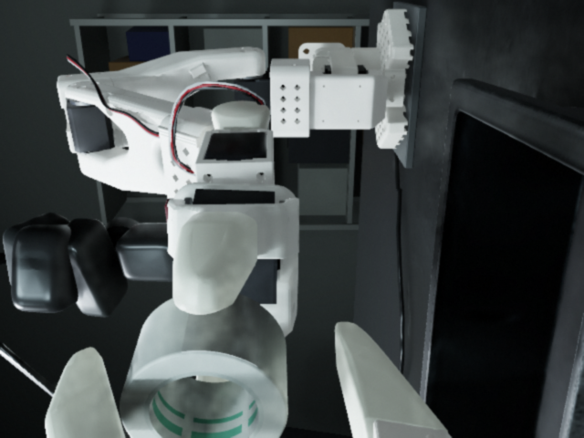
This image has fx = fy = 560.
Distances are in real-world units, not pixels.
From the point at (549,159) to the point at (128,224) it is 17.0 cm.
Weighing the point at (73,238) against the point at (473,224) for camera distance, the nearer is the point at (473,224).
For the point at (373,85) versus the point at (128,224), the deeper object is the point at (373,85).
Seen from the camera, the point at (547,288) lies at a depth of 19.9 cm.
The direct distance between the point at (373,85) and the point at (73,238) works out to 24.5 cm.
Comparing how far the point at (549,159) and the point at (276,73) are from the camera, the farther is the point at (276,73).
